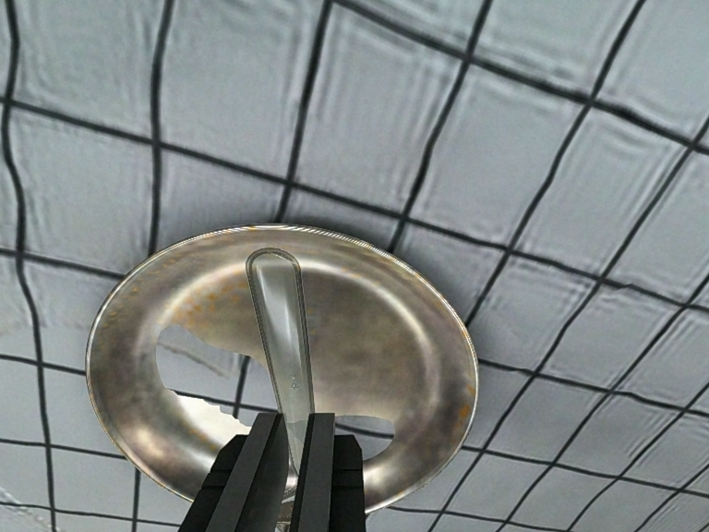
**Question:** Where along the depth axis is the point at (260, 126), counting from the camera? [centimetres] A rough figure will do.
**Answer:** 9 centimetres.

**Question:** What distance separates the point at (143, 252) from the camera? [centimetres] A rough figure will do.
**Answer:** 11 centimetres.

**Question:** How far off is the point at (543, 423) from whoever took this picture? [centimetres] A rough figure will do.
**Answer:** 14 centimetres.

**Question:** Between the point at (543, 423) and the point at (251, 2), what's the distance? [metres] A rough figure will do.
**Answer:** 0.19 metres.

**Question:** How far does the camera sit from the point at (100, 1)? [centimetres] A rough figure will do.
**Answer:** 8 centimetres.

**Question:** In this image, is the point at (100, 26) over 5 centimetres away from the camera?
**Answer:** Yes.

